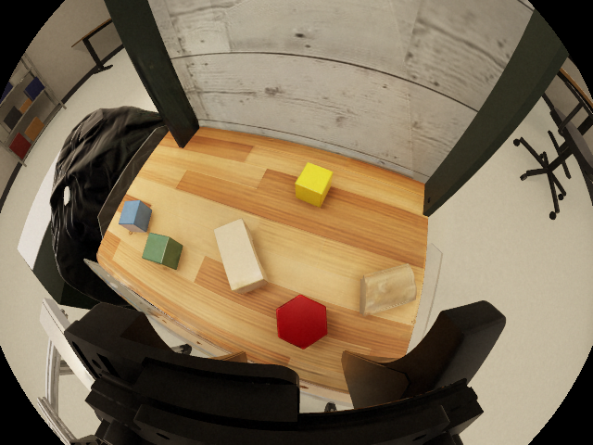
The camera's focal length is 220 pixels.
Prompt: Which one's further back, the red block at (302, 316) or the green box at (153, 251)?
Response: the green box

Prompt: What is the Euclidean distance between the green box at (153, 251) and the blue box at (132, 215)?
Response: 6.0 centimetres

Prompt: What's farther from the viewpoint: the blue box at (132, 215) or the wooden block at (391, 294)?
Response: the blue box

